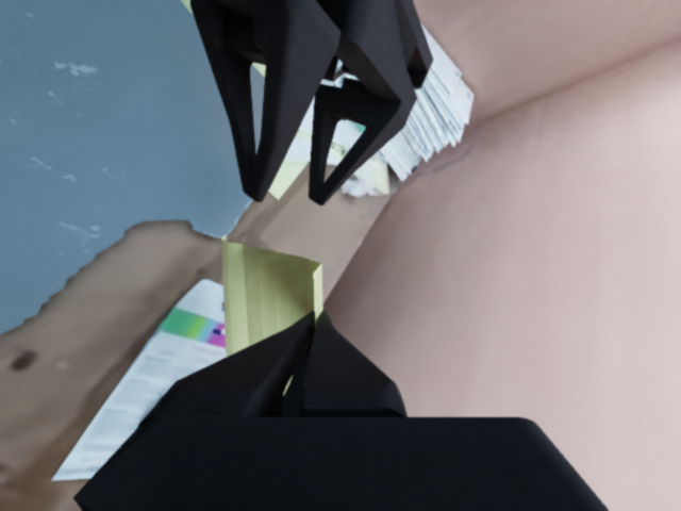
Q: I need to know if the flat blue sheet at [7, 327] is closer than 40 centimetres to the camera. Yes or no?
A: Yes.
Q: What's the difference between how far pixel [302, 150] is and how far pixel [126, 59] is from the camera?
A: Estimated 15.3 centimetres.
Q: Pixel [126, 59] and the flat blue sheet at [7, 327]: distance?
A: Straight line: 30.7 centimetres.
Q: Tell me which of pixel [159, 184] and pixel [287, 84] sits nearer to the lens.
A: Pixel [287, 84] sits closer.
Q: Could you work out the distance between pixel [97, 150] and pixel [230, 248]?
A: roughly 20.7 centimetres
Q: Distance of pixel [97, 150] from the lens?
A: About 22.7 centimetres from the camera.
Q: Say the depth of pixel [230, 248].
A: Maybe 18.4 centimetres.
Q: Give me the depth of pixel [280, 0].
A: I'd say 5.7 centimetres.
